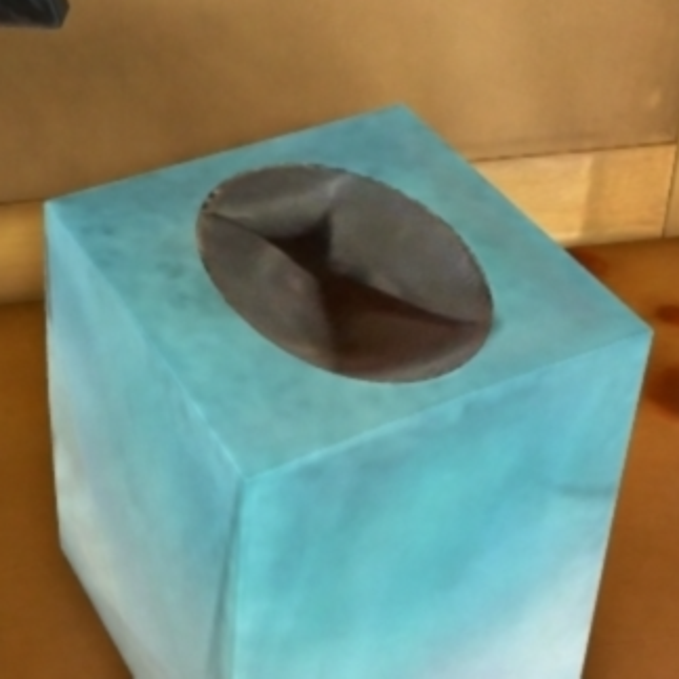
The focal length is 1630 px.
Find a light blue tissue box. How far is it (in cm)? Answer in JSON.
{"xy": [326, 511], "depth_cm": 36.5}
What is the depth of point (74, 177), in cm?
57.0
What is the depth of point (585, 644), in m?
0.448
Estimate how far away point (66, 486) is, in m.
0.469
